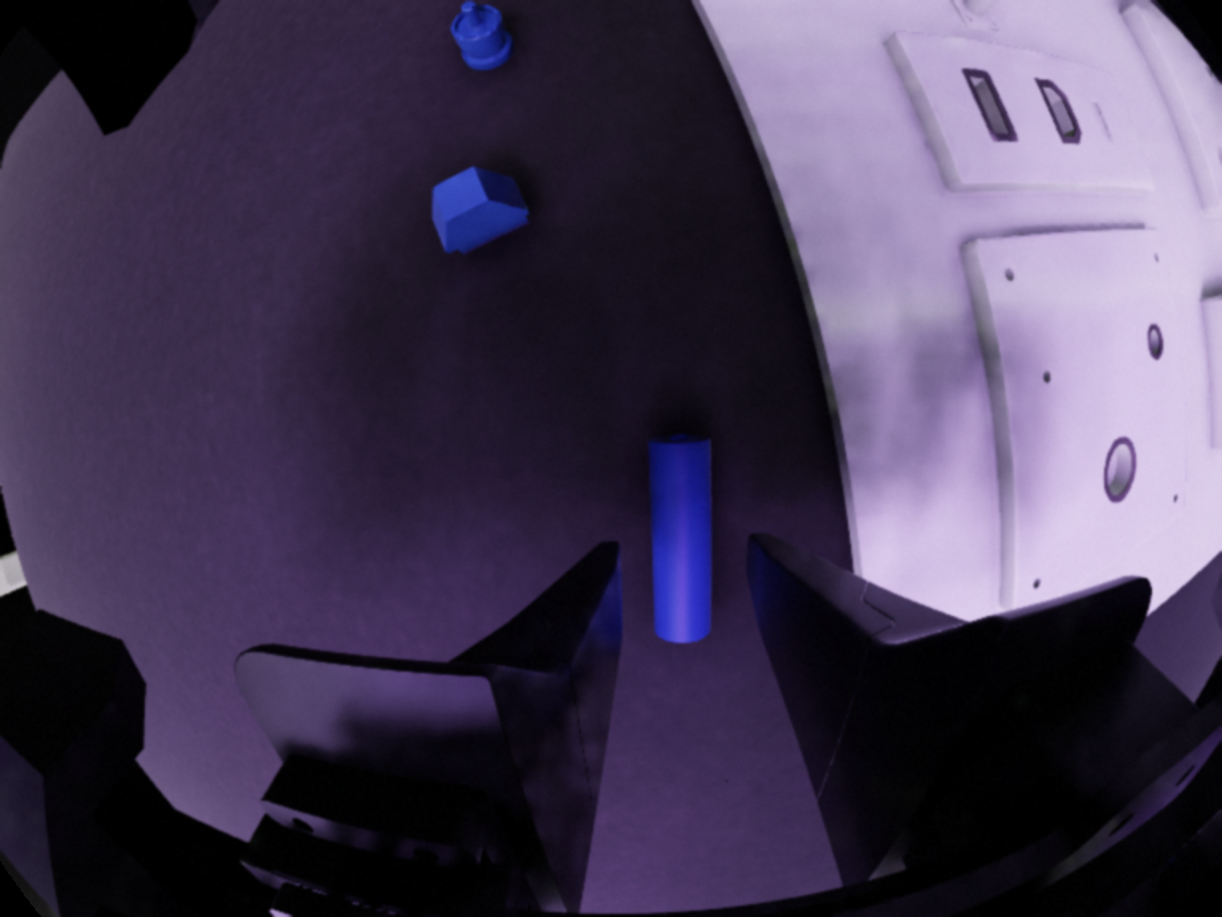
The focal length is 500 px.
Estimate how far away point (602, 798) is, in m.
0.14
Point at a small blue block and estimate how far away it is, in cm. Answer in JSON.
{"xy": [474, 215], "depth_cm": 9.5}
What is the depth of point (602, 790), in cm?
14.2
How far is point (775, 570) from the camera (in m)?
0.09
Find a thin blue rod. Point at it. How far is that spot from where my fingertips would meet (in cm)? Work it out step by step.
Where the fingertips would meet: pixel (684, 560), depth: about 10.9 cm
Thin blue rod: pixel (672, 515), depth: about 11.2 cm
Forward = object depth - fingertip depth = 11.2 - 10.9 = 0.3 cm
Right of the fingertips: about -0.2 cm
Down from the fingertips: about -1.0 cm
Distance = sqrt(forward^2 + right^2 + down^2) = sqrt(0.3^2 + (-0.2)^2 + (-1.0)^2) = 1.1 cm
